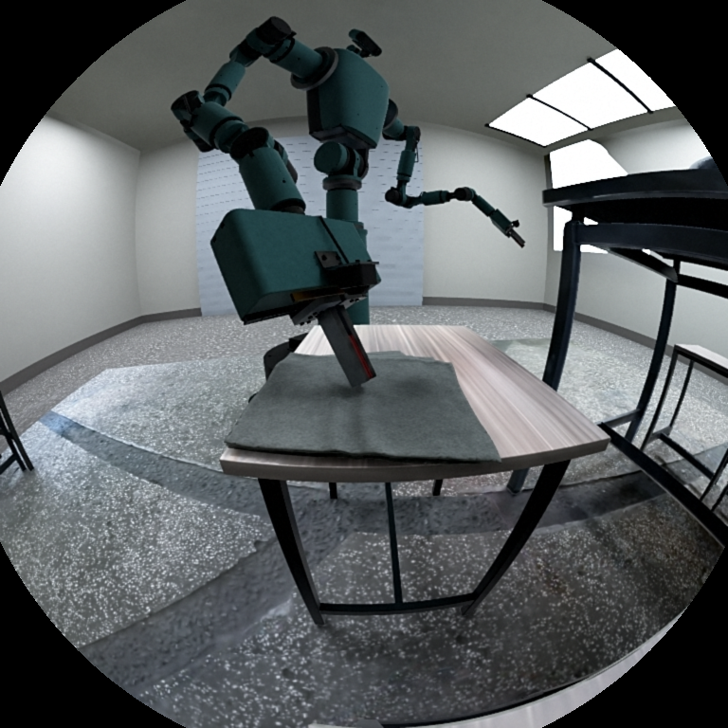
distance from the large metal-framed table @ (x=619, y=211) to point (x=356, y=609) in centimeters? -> 88.3 cm
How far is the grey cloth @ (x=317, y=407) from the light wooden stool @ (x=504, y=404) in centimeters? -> 16.8 cm
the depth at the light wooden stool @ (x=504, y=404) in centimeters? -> 23.4 cm
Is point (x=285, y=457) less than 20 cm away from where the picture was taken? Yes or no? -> yes
